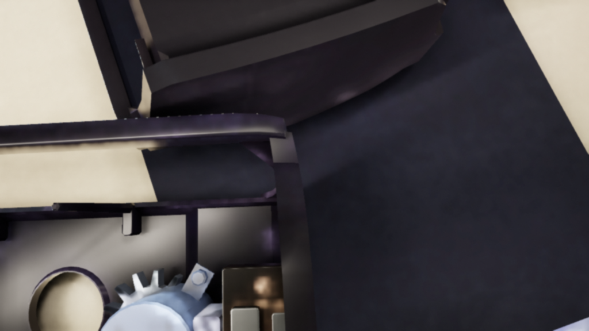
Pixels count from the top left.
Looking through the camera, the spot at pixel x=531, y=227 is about 14.1 cm away.
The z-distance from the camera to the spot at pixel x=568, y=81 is 15.0 cm.
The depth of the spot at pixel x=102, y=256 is 13.9 cm.
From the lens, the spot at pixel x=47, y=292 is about 15.1 cm away.
